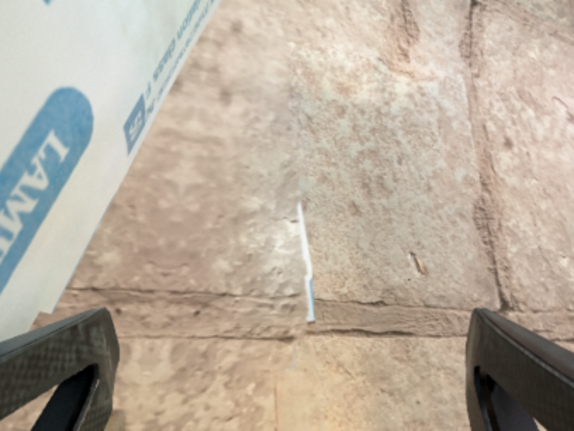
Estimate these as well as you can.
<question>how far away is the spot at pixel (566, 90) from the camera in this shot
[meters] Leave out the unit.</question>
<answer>0.98</answer>
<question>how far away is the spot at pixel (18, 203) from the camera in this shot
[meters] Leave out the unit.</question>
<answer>0.08</answer>
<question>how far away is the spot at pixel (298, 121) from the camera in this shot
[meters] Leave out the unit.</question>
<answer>0.66</answer>
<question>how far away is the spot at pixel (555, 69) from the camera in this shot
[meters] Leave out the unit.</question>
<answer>0.99</answer>
